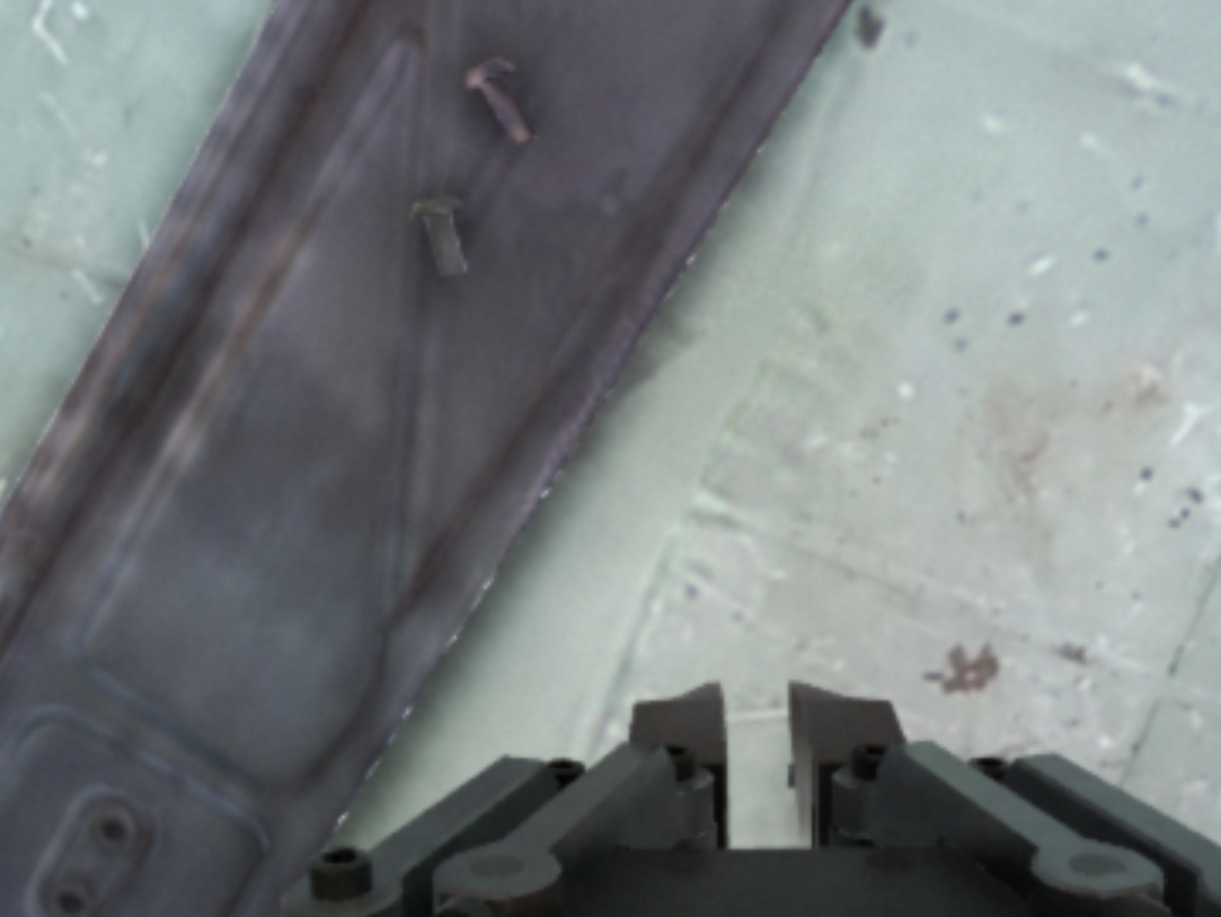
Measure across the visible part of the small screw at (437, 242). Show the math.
Physical size ~ 1.3 cm
Edges: (433, 200), (441, 277)
Size in the image = sqrt((441 - 433)**2 + (277 - 200)**2) = 77 px
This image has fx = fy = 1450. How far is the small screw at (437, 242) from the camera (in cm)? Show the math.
Distance = focal length * physical size / size in the image = 1450 * 1.3 / 77 = 24.5 cm
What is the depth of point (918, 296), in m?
0.260
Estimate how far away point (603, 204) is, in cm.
25.4
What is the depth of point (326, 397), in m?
0.260
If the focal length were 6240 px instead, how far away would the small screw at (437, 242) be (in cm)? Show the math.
Distance = focal length * physical size / size in the image = 6240 * 1.3 / 77 = 105.4 cm
